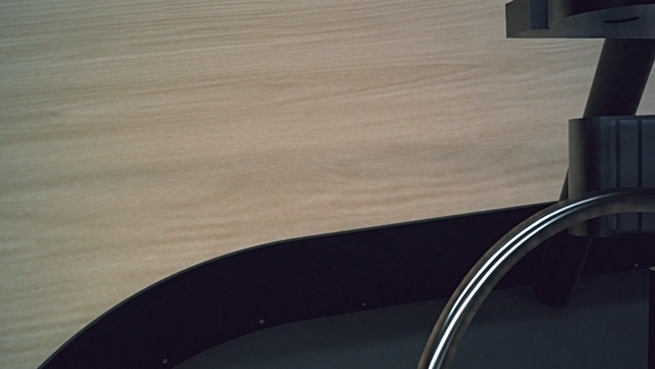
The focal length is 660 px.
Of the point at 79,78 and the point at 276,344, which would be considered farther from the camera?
the point at 79,78

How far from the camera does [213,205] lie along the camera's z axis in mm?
231

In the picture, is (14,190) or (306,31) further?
(306,31)

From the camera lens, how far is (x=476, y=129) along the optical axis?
265 mm

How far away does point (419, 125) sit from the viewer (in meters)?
0.268

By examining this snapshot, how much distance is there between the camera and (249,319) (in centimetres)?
18.2

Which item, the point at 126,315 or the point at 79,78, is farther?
the point at 79,78

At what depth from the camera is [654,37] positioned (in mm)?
70

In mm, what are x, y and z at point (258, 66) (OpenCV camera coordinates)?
(-32, -55, 307)

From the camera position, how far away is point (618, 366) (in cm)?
17.6

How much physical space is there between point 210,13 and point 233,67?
6.1cm

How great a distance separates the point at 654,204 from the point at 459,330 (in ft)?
0.126

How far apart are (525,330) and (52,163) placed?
0.591ft

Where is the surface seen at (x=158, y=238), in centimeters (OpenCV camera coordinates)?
(-5.6, 1.8, 21.9)

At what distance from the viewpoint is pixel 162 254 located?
213 mm

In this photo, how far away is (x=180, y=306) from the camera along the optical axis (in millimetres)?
167

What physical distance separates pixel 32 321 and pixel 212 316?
58 mm

